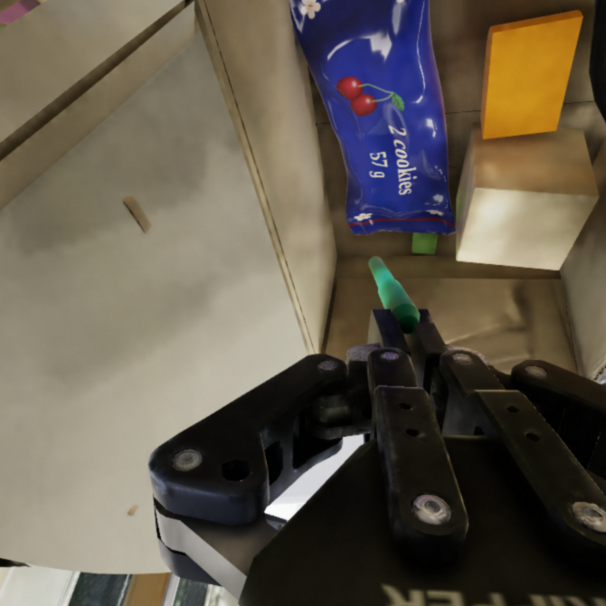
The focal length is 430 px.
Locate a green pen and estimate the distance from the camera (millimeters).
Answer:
[392, 292], 176 millimeters

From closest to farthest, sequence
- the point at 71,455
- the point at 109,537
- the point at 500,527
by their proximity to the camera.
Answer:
the point at 500,527 < the point at 71,455 < the point at 109,537

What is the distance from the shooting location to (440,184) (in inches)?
9.50

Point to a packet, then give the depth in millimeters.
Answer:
[397, 127], 211 millimeters

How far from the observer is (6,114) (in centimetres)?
7.7

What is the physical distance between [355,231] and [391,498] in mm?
230

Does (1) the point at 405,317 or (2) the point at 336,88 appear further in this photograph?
(2) the point at 336,88

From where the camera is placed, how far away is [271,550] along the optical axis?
68mm

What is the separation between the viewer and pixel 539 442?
82mm

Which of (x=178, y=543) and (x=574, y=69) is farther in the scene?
(x=574, y=69)

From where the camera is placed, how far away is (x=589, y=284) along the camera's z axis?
23.7cm

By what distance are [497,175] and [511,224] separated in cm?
2.7

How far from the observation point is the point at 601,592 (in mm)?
61

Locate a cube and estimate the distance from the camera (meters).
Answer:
[520, 211], 0.211 meters

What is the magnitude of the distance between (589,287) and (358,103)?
0.158m

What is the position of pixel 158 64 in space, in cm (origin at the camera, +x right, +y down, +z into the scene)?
(-3.5, -5.7, 10.6)

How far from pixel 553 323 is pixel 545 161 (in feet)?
0.331

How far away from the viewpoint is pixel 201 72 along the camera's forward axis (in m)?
0.120

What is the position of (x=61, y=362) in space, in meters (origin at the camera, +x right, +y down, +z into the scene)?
(-0.060, 0.015, 0.107)

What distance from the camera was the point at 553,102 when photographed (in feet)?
0.642
